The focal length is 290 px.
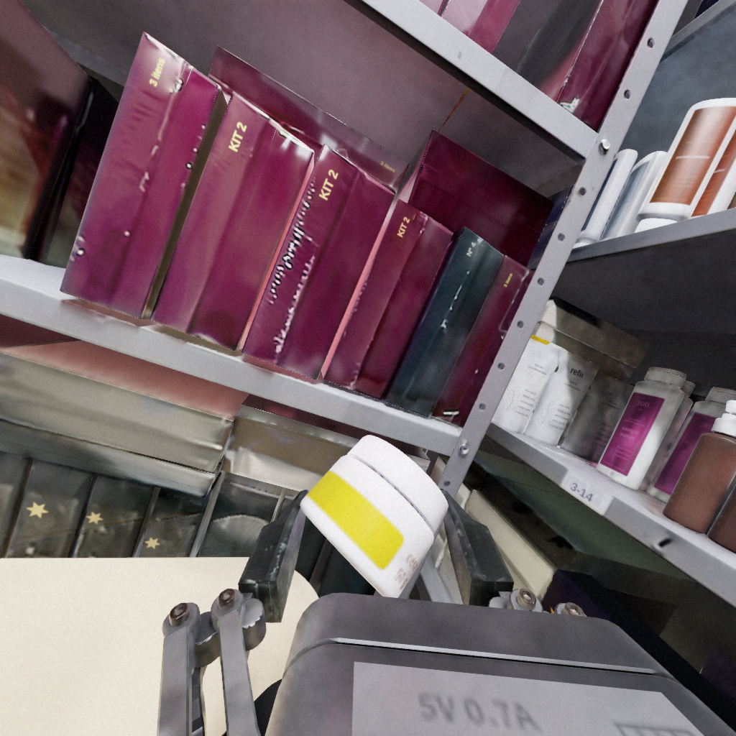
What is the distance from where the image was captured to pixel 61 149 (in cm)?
31.7

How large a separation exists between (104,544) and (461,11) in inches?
26.27

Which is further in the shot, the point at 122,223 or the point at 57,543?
the point at 57,543

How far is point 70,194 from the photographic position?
0.338 metres

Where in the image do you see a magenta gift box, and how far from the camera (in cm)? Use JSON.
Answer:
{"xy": [301, 333], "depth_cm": 29.3}

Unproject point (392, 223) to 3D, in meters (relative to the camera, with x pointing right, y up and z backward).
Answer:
(0.026, 0.151, -0.304)

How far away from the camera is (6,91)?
0.838ft

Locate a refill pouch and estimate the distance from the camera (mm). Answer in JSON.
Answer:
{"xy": [561, 382], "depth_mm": 579}

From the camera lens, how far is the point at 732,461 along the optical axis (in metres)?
0.318

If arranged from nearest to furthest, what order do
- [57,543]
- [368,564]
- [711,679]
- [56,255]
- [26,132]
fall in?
[368,564], [26,132], [57,543], [56,255], [711,679]

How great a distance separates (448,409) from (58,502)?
44.3cm

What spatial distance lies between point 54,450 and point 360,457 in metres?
0.347

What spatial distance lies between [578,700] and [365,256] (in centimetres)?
30.6

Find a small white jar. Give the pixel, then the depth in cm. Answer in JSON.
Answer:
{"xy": [384, 553], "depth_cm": 11.7}

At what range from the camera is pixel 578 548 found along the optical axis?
0.436 meters

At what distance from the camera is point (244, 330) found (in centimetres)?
28.3

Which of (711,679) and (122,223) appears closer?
(122,223)

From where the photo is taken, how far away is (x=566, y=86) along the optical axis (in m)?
0.298

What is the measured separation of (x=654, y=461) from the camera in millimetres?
469

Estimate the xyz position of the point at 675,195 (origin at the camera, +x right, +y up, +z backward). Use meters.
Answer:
(0.435, 0.245, -0.413)
